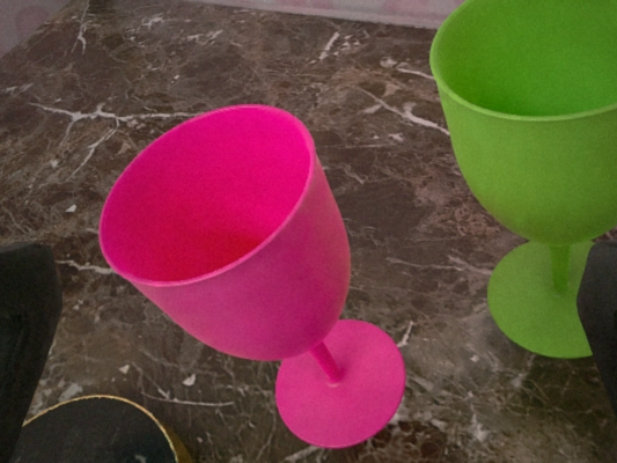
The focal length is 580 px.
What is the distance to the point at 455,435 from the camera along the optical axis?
0.285m

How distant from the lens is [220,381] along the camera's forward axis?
0.349 meters

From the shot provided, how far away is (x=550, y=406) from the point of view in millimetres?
278

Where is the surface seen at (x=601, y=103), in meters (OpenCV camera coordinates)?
(0.123, -0.054, 0.244)

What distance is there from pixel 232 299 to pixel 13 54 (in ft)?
2.389

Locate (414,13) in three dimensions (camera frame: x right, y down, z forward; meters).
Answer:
(0.100, -0.204, 0.544)

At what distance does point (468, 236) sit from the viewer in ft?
1.158

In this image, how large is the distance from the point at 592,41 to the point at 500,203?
0.078 meters

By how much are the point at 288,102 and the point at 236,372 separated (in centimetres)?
24.7

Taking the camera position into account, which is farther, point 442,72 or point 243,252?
point 243,252

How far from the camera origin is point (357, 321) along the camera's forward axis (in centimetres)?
34.1

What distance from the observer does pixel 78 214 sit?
1.640 feet

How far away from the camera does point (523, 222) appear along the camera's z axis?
21.7 cm

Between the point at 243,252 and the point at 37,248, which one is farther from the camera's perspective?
the point at 243,252

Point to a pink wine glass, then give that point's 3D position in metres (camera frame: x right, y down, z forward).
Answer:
(277, 269), at (-0.010, 0.012, 0.186)

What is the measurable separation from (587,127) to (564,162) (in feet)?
0.050

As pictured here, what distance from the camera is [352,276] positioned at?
0.364m

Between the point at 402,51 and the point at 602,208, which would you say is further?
the point at 402,51
